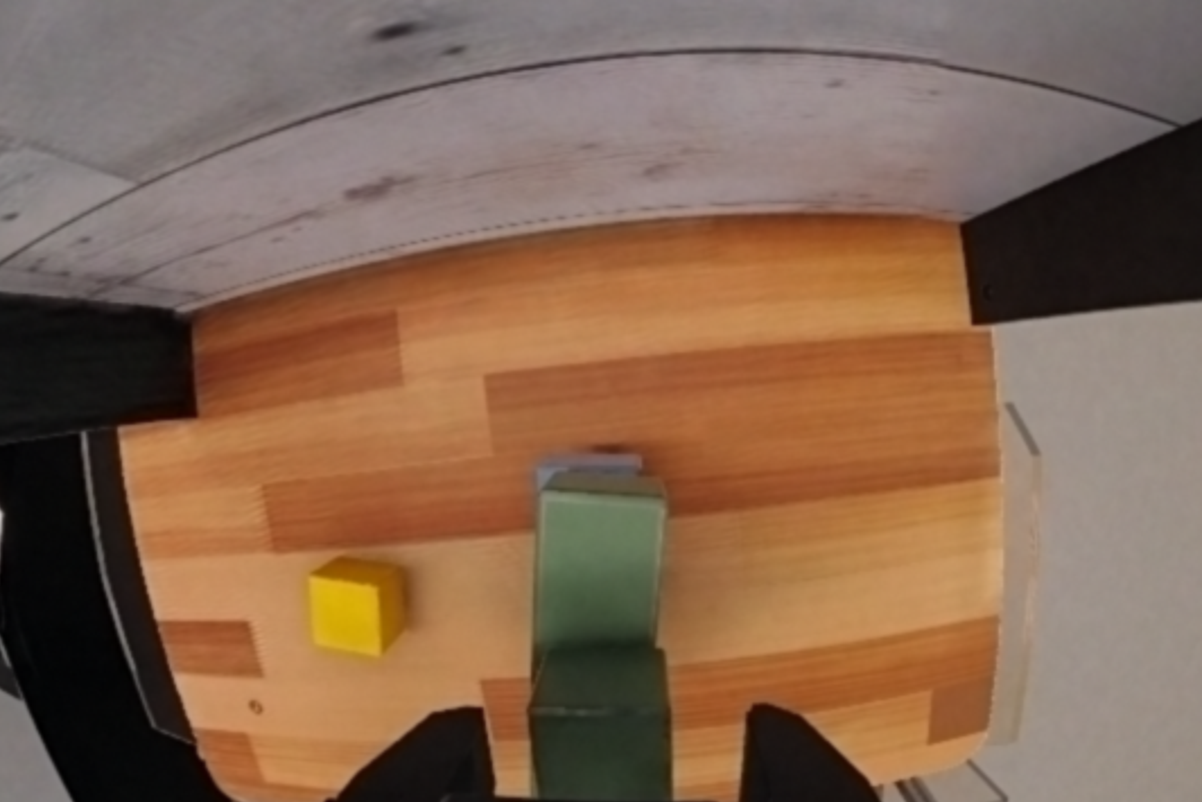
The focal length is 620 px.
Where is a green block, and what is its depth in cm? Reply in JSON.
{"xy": [613, 572], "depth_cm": 14.0}
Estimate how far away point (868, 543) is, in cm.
23.0
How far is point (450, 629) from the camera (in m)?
0.234
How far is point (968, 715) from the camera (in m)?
0.242
